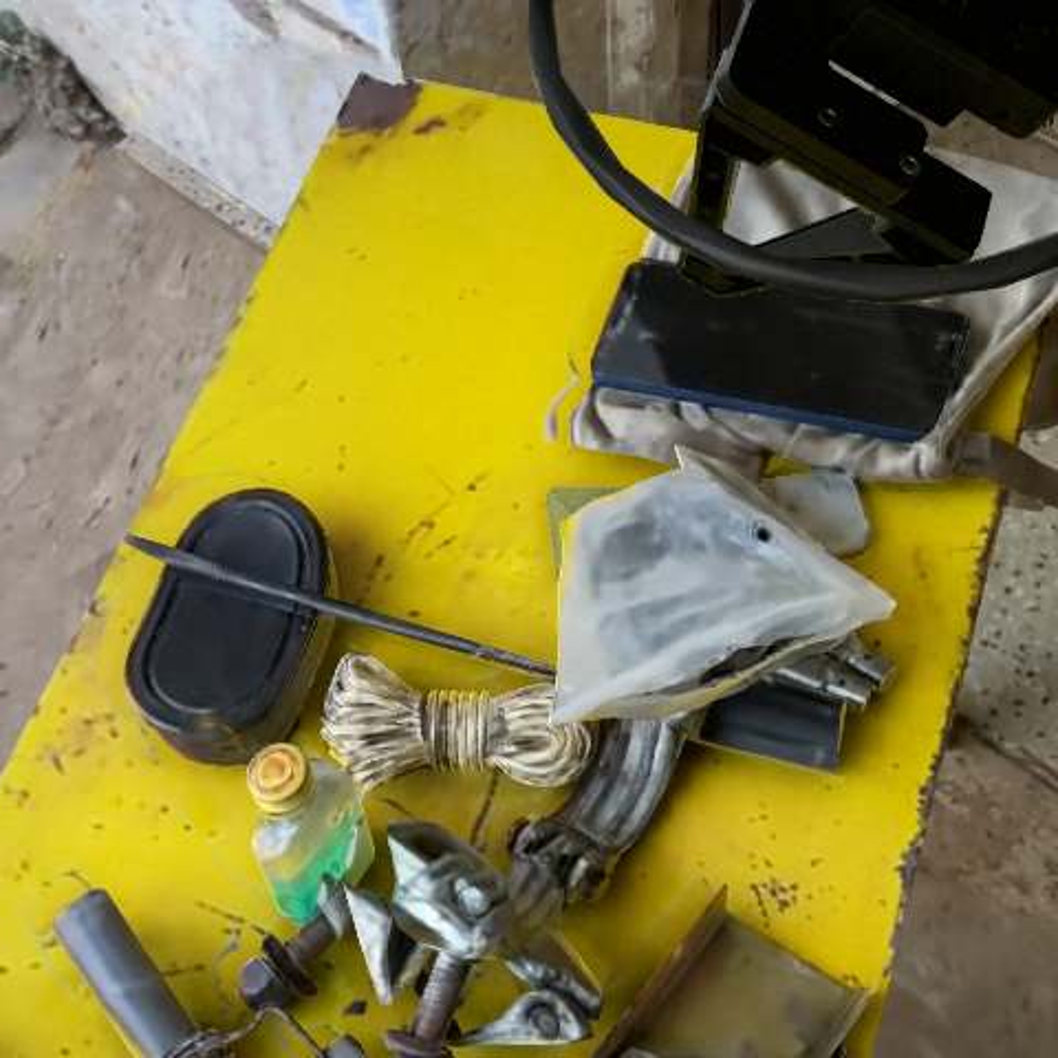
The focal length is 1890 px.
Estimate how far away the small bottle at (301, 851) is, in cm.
69.9
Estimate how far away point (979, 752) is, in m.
1.274
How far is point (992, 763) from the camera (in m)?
1.268
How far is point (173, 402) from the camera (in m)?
1.542
